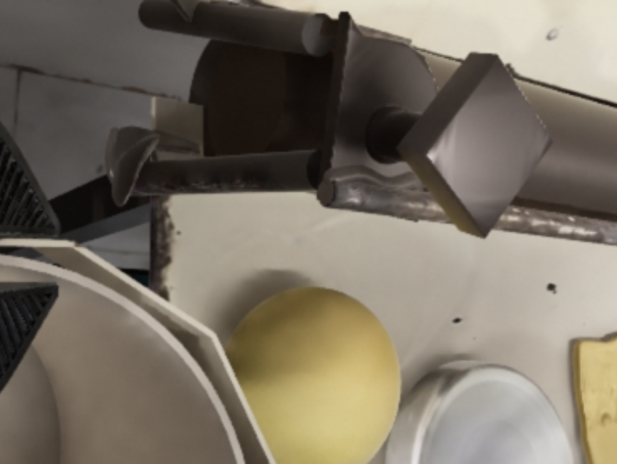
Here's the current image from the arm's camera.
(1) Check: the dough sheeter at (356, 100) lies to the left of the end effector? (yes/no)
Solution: No
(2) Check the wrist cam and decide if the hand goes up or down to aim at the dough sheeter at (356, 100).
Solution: Up
